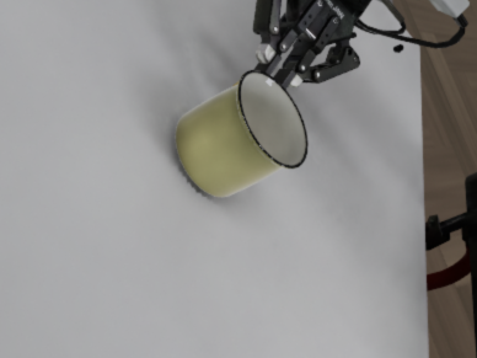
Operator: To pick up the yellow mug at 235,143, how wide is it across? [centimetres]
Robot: Roughly 8.5cm
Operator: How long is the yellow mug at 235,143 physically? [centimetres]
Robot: Roughly 12.2cm
